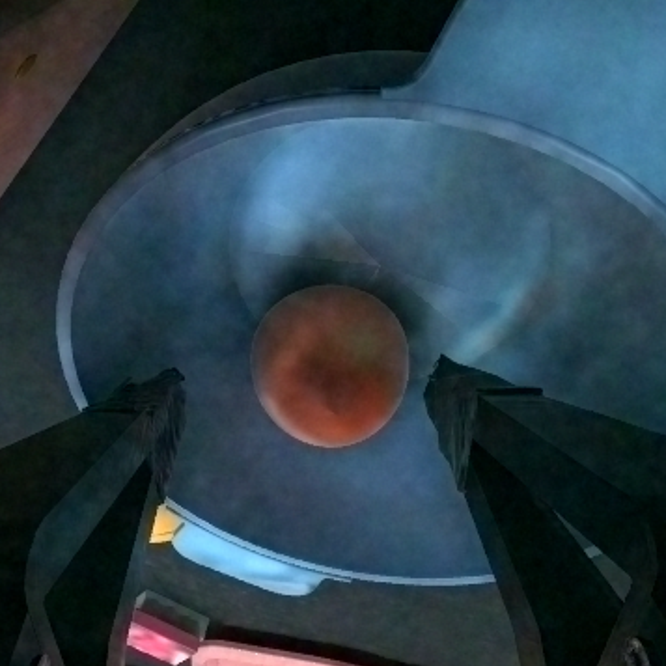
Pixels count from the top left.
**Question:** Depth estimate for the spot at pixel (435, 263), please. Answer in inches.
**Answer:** 6.2

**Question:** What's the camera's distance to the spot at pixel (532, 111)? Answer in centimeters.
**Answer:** 8.1

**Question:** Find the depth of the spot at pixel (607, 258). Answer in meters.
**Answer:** 0.137

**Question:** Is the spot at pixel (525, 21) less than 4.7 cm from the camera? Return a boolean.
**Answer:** False

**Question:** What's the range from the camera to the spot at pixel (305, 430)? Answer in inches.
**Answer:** 5.9

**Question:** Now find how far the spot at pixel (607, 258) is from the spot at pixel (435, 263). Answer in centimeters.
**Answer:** 3.7

